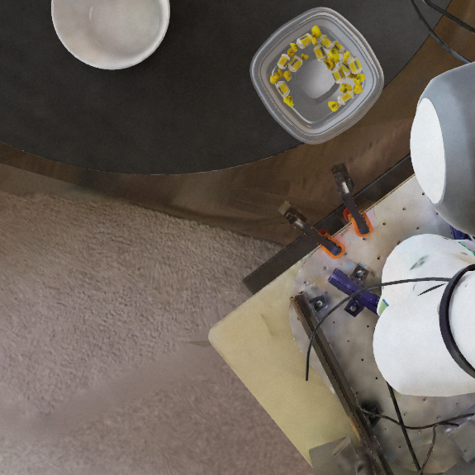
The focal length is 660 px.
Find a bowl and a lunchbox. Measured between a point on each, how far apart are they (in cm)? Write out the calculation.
Bowl: at (96, 10), depth ≈ 97.9 cm
Lunchbox: at (311, 83), depth ≈ 101.8 cm
Gap across the image ≈ 33.6 cm
Depth gap = 101.8 − 97.9 = 3.9 cm
Straight-line distance = √(gap across the image² + depth gap²) = √(33.6² + 3.9²) = 33.8 cm
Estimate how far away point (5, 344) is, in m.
1.779
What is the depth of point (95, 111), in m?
1.005
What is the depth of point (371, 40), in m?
1.018
